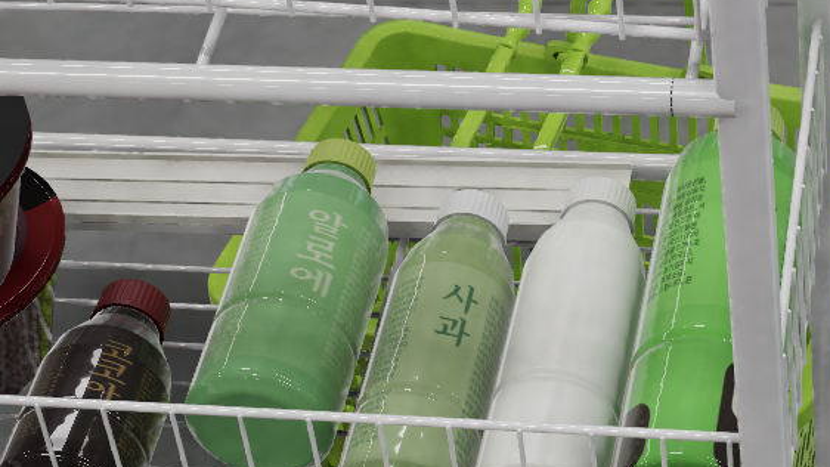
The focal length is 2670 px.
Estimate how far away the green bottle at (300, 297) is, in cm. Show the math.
Real size ≈ 6.2 cm
Edge pixels: (229, 273), (369, 320)
Size in pixels = sqrt((369 - 229)^2 + (320 - 273)^2) = 148 px
Distance from the camera = focal length * real size / size in pixels = 2670 * 6.2 / 148 = 111.9 cm
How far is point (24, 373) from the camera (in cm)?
113.8
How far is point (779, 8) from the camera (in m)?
1.89
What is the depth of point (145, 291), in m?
1.13
